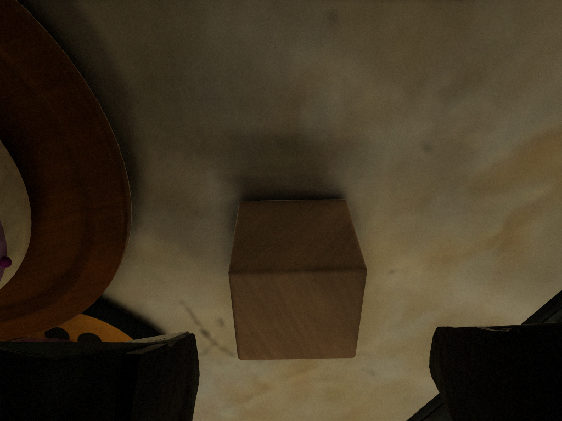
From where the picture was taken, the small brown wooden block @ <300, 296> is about 8.6 cm away.
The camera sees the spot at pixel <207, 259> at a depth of 11.9 cm.
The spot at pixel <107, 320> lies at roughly 12.7 cm from the camera.
